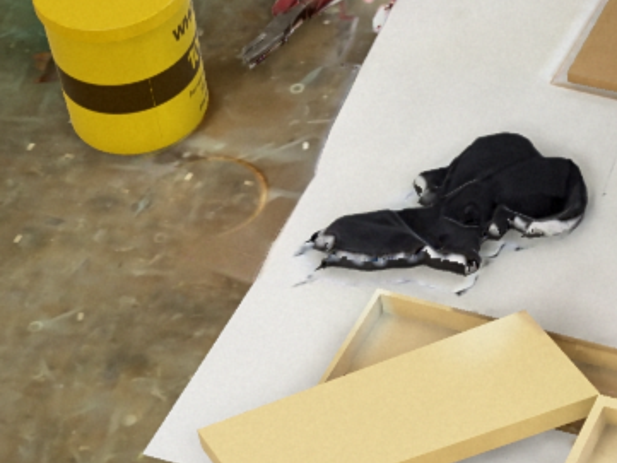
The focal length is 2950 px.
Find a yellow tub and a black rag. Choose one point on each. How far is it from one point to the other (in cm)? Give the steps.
Yellow tub: at (135, 117), depth ≈ 213.0 cm
Black rag: at (453, 197), depth ≈ 206.9 cm
Offset across the image ≈ 23.8 cm
Depth offset = 213.0 − 206.9 = 6.1 cm
Straight-line distance = √(offset across the image² + depth offset²) = √(23.8² + 6.1²) = 24.6 cm
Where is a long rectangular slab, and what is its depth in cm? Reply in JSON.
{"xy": [457, 400], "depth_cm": 189.9}
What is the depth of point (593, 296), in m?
2.01
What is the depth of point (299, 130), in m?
2.16
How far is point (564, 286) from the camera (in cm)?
202.1
